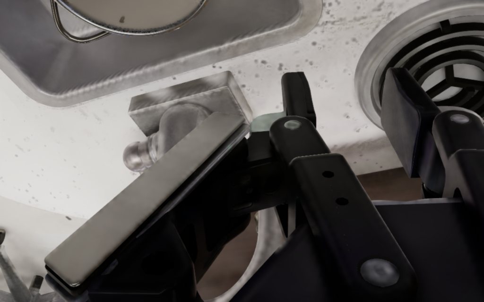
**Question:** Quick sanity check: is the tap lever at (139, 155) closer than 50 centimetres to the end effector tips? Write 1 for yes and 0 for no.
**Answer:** 1

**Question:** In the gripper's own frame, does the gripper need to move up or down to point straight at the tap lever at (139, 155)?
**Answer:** down

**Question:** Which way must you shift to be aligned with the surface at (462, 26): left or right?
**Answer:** right

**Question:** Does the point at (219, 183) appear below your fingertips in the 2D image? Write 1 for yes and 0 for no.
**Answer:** 1

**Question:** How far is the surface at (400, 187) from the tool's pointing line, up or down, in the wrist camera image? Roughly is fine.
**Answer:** 18 centimetres down

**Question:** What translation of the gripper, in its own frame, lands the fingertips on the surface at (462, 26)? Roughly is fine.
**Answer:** 11 centimetres to the right, then 2 centimetres down, then 15 centimetres forward

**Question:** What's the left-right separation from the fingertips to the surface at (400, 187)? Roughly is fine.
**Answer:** 11 centimetres to the right

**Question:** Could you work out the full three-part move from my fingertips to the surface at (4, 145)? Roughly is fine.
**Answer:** 26 centimetres to the left, then 16 centimetres down, then 23 centimetres forward

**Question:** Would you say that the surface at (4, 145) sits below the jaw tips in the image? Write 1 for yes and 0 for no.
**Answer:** 1

